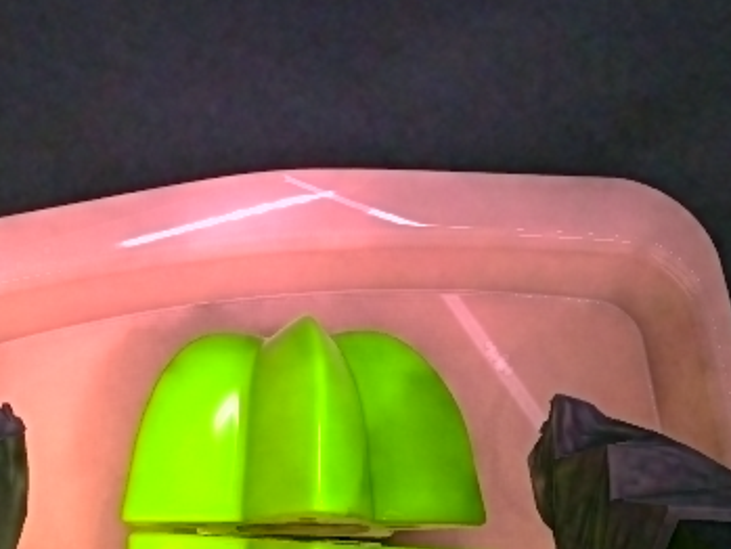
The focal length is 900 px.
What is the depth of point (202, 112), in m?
0.176
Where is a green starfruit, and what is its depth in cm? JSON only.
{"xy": [342, 430], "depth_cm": 11.5}
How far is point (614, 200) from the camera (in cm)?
15.7
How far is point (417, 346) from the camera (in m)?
0.162
